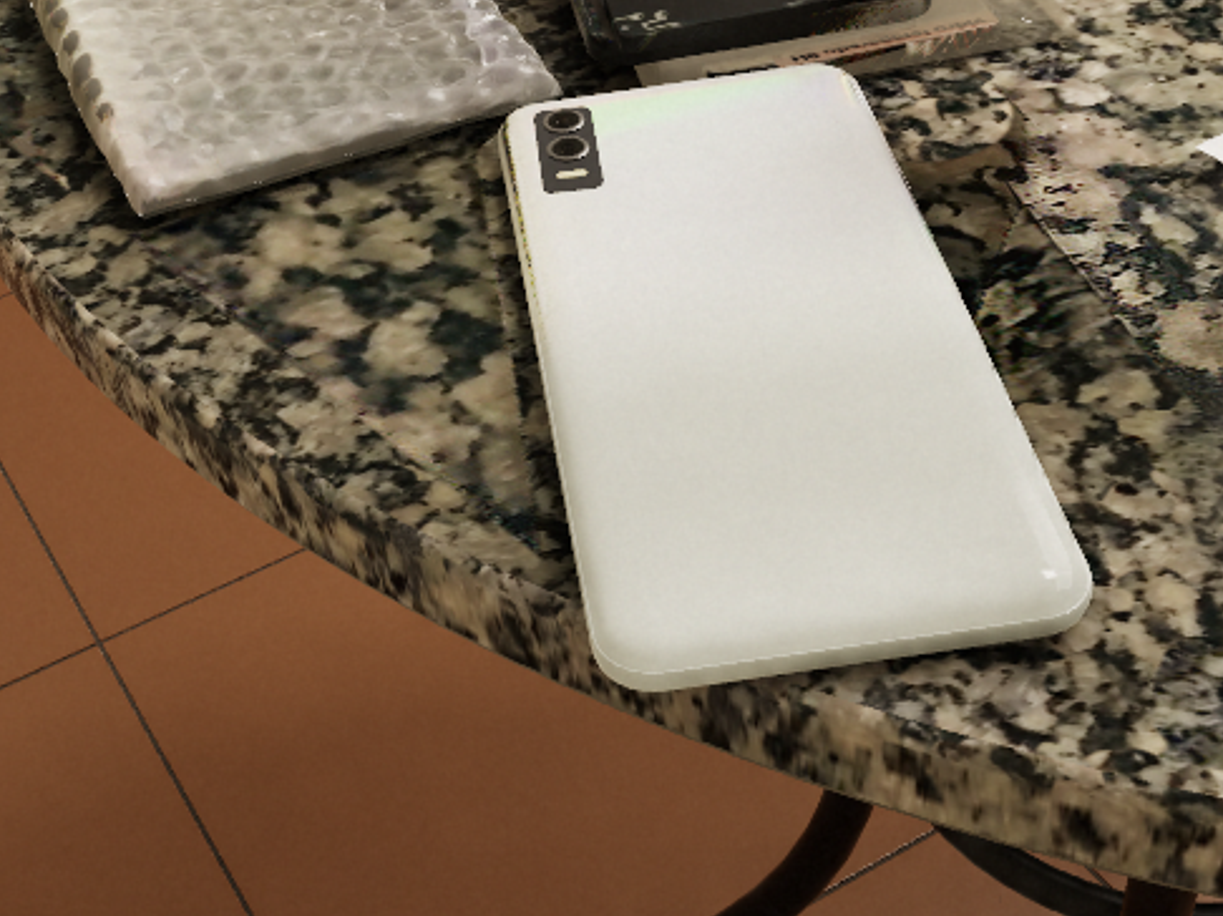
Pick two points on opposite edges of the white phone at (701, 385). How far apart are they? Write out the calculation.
Actual span ~ 7.4 cm
Opposite edges: (548, 414), (978, 335)
Span in the image = sqrt((978 - 548)**2 + (414 - 335)**2) = 437 px
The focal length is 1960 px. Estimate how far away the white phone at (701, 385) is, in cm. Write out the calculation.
Distance = focal length * actual span / span in the image = 1960 * 7.4 / 437 = 33.2 cm
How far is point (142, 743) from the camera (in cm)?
127.1
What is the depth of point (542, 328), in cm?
34.7
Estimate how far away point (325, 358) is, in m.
0.358
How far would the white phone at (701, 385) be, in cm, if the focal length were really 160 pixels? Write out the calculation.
Distance = focal length * actual span / span in the image = 160 * 7.4 / 437 = 2.7 cm
